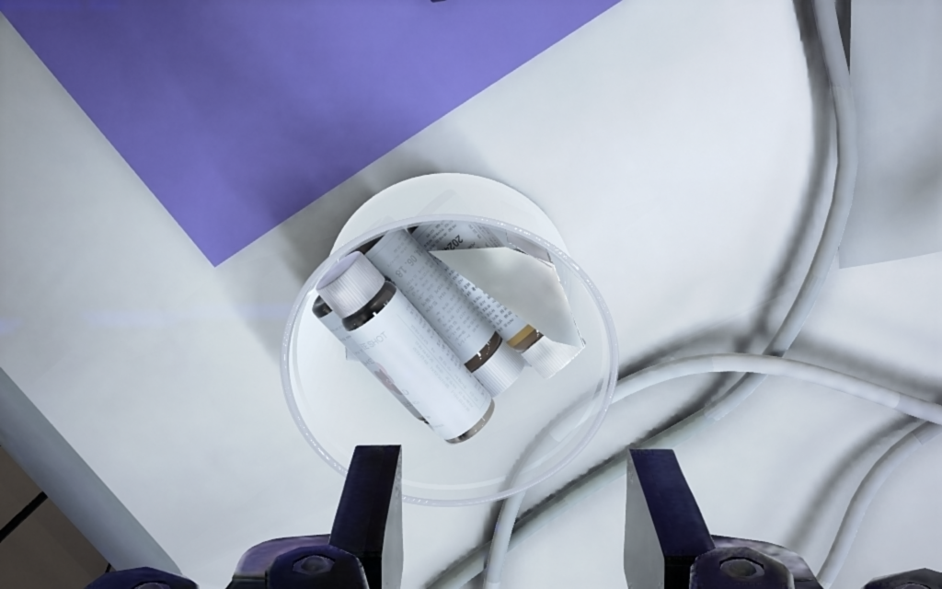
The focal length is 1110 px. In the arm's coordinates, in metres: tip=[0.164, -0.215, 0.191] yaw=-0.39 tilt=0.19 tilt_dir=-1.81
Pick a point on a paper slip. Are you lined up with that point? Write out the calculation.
Paper slip: pixel (537, 293)
Going straight down, the gripper lands at: (469, 80)
Error right in the image ~ 0.024 m
Error up in the image ~ -0.063 m
Image right, in the arm's axes = (cos(yaw), sin(yaw)) = (cos(-0.39), sin(-0.39)) = (0.925, -0.380)
Image up, in the arm's axes = (-sin(yaw), cos(yaw)) = (0.380, 0.925)
Move = error right * image right + error up * image up = 0.024 * (0.925, -0.380) + (-0.063) * (0.380, 0.925) = (-0.002, -0.067) m
New position = tip + move = (0.164, -0.215) + (-0.002, -0.067) = (0.162, -0.282) m
Length of the move = sqrt((-0.002)**2 + (-0.067)**2) = 0.067 m
Lined up (within 0.02 m)? 0.067 >= 0.02, so no
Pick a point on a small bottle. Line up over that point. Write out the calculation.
Small bottle: pixel (425, 382)
Going straight down, the gripper lands at: (469, 80)
Error right in the image ~ -0.017 m
Error up in the image ~ -0.091 m
Image right, in the arm's axes = (cos(yaw), sin(yaw)) = (cos(-0.39), sin(-0.39)) = (0.925, -0.380)
Image up, in the arm's axes = (-sin(yaw), cos(yaw)) = (0.380, 0.925)
Move = error right * image right + error up * image up = -0.017 * (0.925, -0.380) + (-0.091) * (0.380, 0.925) = (-0.050, -0.078) m
New position = tip + move = (0.164, -0.215) + (-0.050, -0.078) = (0.114, -0.293) m
Length of the move = sqrt((-0.050)**2 + (-0.078)**2) = 0.093 m
Lined up already (within 0.02 m)? 0.093 >= 0.02, so no
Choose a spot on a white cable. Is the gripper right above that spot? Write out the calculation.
White cable: pixel (831, 35)
Going straight down, the gripper lands at: (469, 80)
Error right in the image ~ 0.130 m
Error up in the image ~ 0.021 m
Image right, in the arm's axes = (cos(yaw), sin(yaw)) = (cos(-0.39), sin(-0.39)) = (0.925, -0.380)
Image up, in the arm's axes = (-sin(yaw), cos(yaw)) = (0.380, 0.925)
Move = error right * image right + error up * image up = 0.130 * (0.925, -0.380) + 0.021 * (0.380, 0.925) = (0.128, -0.030) m
New position = tip + move = (0.164, -0.215) + (0.128, -0.030) = (0.292, -0.245) m
Length of the move = sqrt(0.128**2 + (-0.030)**2) = 0.131 m
Lined up (within 0.02 m)? 0.131 >= 0.02, so no
